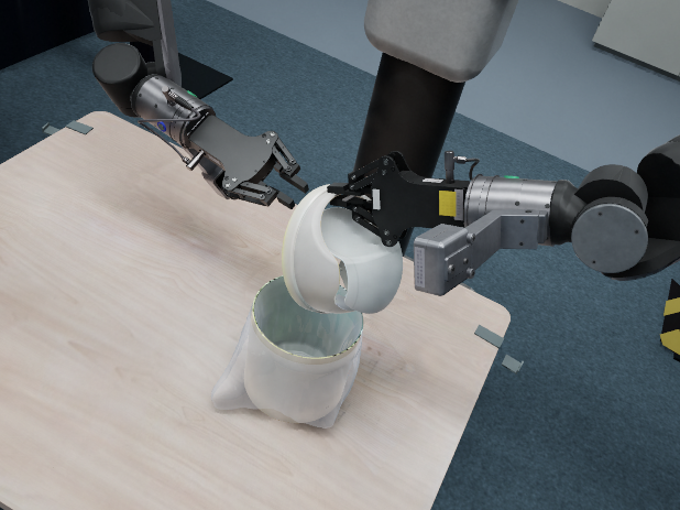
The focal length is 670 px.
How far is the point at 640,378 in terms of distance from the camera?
178.4cm

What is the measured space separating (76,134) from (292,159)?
1.770ft

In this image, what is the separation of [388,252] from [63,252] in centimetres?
52.1

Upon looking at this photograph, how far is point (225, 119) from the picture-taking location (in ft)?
7.446

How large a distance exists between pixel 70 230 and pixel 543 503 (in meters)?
1.132

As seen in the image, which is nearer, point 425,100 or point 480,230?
point 480,230

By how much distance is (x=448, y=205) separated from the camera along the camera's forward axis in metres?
0.607

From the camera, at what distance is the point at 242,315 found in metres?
0.926

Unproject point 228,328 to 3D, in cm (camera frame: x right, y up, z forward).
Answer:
(-15.0, -9.9, 90.5)

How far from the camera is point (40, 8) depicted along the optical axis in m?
2.220

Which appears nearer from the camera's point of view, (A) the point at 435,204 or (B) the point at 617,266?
(B) the point at 617,266

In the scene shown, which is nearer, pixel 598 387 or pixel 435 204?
pixel 435 204

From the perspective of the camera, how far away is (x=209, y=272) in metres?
0.971

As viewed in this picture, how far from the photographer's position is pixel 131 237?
3.254 feet

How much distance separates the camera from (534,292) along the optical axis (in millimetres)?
1948

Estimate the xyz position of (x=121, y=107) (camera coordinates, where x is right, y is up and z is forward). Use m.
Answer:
(-0.269, 0.182, 0.837)

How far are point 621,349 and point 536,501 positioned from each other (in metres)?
0.594

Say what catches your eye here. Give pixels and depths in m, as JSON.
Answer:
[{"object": "tabletop bin", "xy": [304, 383], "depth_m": 0.757}]
